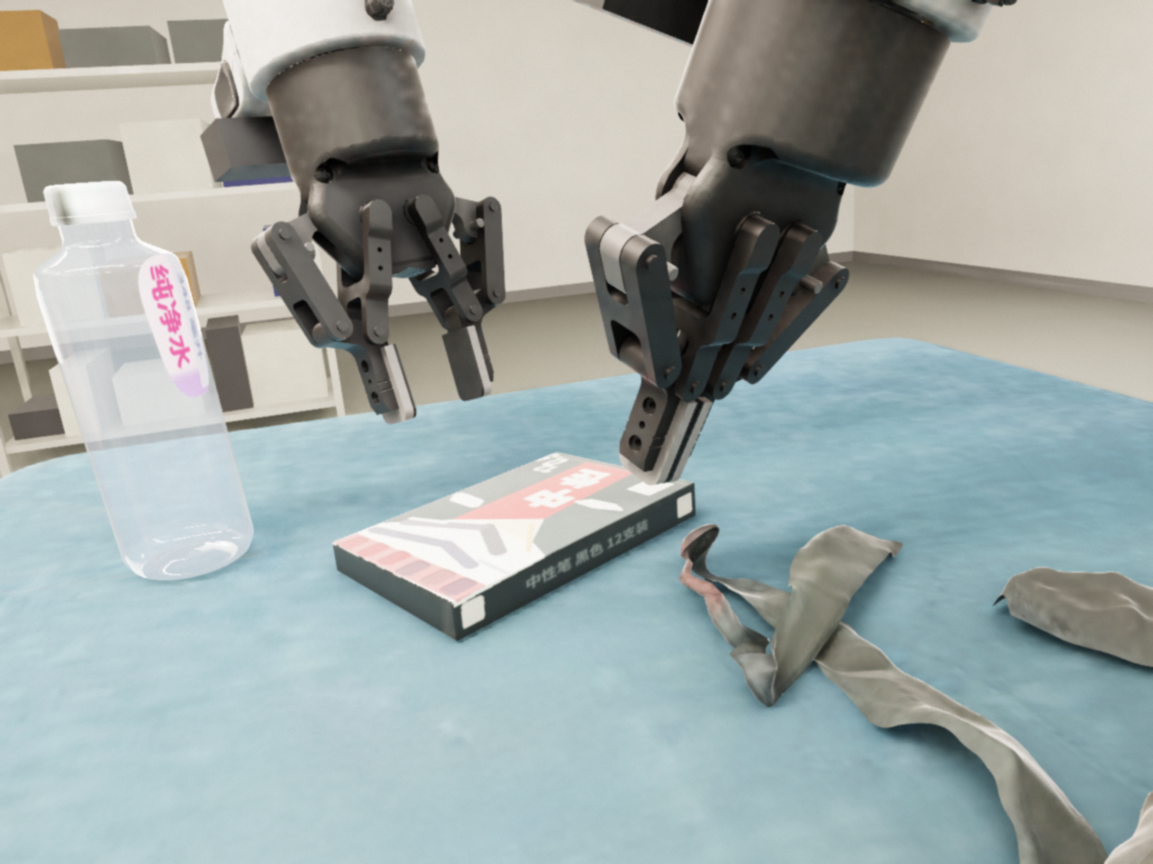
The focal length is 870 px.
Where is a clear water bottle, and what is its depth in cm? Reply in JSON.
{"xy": [156, 424], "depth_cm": 37.3}
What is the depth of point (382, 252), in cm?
41.9
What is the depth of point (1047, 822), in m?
0.207
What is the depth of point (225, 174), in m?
0.456
